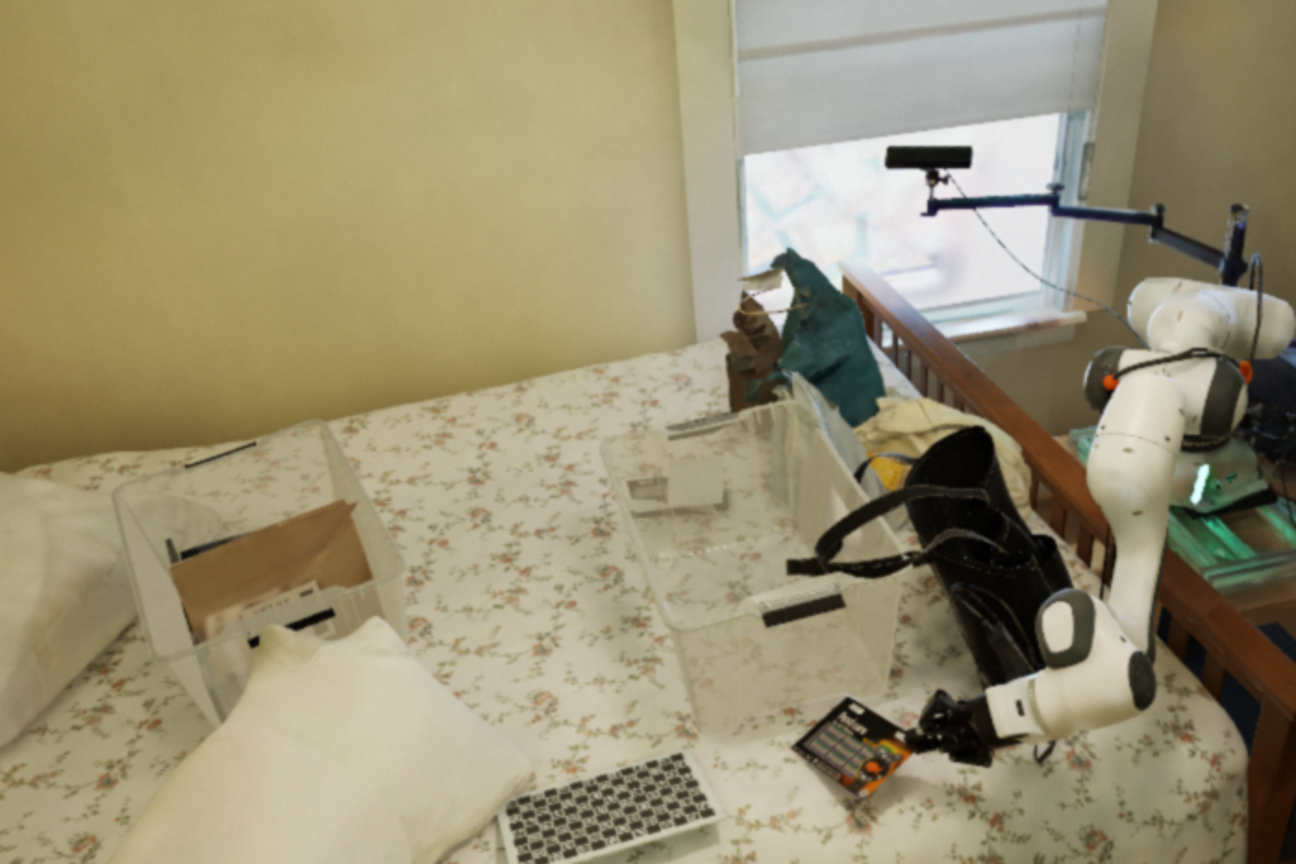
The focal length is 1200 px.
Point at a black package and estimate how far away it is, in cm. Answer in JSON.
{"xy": [865, 739], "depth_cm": 174.8}
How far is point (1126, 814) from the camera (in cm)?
172.6
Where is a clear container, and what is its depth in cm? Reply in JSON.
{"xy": [678, 518], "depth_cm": 221.1}
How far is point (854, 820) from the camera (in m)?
1.684
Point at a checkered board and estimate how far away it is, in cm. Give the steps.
Pixel: (667, 805)
Endpoints: (503, 842), (707, 783)
Apparent size = sqrt((707 - 503)^2 + (842 - 783)^2) = 212 px
Real size ≈ 30.1 cm
Depth = focal length * real size / apparent size = 1200 * 30.1 / 212 = 170.4 cm
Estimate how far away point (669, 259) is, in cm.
292.3
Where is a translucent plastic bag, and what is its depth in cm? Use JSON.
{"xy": [808, 406], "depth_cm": 210.7}
